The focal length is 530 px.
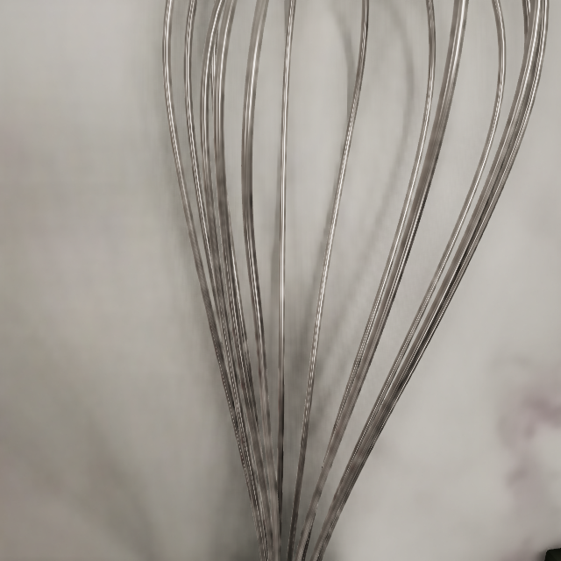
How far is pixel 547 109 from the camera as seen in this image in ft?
0.417

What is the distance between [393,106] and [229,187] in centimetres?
4.2

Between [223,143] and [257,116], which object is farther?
[257,116]

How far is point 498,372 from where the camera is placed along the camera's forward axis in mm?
146

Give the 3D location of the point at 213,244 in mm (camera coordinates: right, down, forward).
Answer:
(-12, -6, 94)

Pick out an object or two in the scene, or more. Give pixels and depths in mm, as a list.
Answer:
- whisk (212, 70): 107 mm

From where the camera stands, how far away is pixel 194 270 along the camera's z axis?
0.126m

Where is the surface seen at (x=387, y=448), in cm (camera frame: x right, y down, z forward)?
(3.0, 4.7, 14.8)

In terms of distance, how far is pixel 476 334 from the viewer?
0.465 feet

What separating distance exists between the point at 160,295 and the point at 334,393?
52mm

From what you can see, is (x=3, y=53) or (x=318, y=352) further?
(x=318, y=352)

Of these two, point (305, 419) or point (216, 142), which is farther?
point (305, 419)

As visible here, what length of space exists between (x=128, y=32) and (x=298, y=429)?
103 millimetres

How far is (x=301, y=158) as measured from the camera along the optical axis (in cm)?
12.2

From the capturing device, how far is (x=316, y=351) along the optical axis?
0.419 feet

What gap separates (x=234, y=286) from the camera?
0.275ft

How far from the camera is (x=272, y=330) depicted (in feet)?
0.436

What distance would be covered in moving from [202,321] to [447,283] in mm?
66
